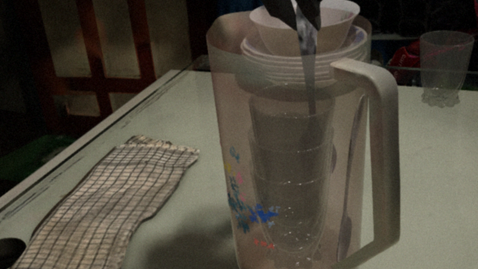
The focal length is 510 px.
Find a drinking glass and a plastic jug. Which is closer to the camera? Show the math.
Drinking glass: at (445, 64), depth ≈ 73.8 cm
Plastic jug: at (306, 152), depth ≈ 38.7 cm
Comparison: 38.7 < 73.8
Closer: plastic jug
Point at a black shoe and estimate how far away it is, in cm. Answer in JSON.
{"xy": [389, 11], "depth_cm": 156.0}
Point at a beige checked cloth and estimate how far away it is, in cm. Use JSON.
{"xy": [75, 228], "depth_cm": 57.8}
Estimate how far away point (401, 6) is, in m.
1.644
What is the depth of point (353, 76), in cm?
34.9
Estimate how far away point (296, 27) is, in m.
0.453
